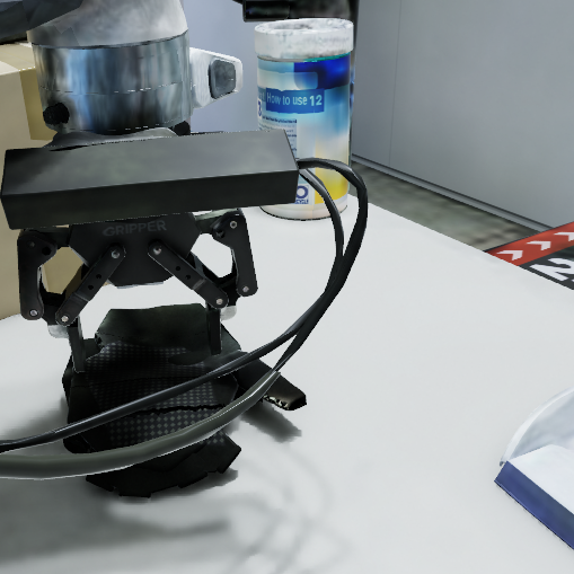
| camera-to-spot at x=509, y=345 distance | 57.7 cm |
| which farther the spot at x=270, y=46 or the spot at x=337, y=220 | the spot at x=270, y=46 |
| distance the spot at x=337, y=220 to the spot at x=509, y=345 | 26.2 cm |
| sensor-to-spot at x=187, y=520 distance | 41.1 cm |
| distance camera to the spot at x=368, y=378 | 53.6 cm |
